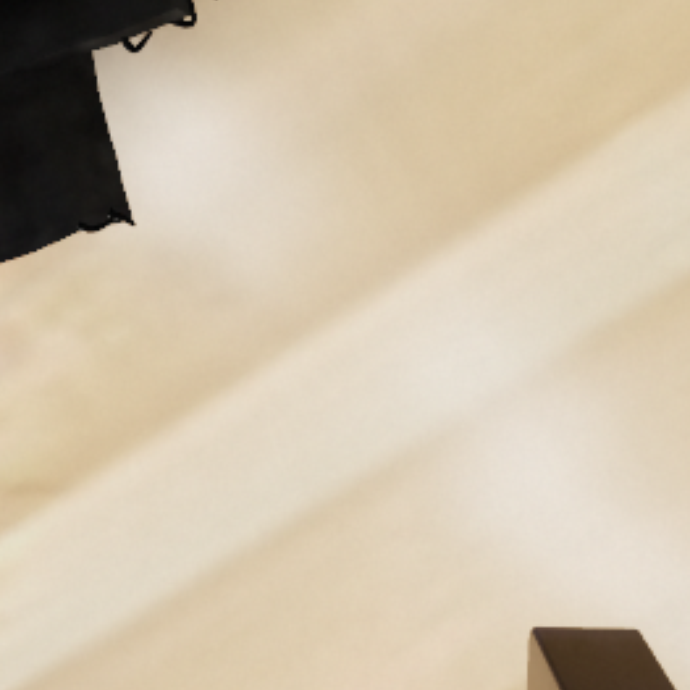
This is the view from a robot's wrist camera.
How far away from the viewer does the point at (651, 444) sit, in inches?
around 10.7 inches
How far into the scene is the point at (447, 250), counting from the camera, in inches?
around 9.9 inches
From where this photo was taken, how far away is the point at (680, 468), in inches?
around 10.8 inches
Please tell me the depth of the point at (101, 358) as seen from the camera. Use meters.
around 0.258 meters
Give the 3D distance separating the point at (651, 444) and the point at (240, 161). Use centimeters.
around 8.4 centimeters
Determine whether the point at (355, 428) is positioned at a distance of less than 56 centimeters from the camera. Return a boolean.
true
